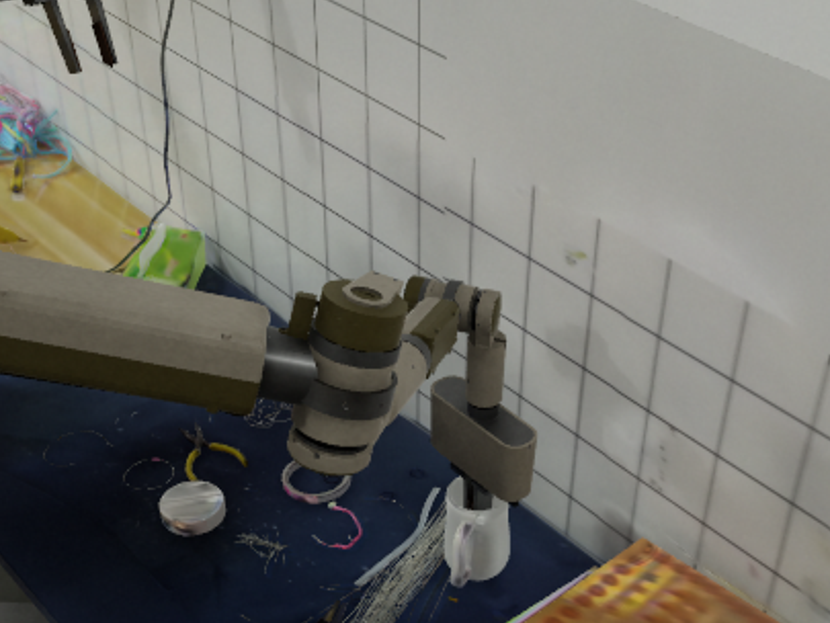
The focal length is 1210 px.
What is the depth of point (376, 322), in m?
0.880
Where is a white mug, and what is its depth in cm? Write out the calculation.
Position in the image: (476, 548)
Edges: (445, 531), (510, 531)
Size in the image = 510 - 445 = 65 px
Physical size ≈ 7.9 cm
Distance = focal length * physical size / size in the image = 1210 * 7.9 / 65 = 147.1 cm
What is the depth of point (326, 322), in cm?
88.6
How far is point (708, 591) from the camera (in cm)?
135.3
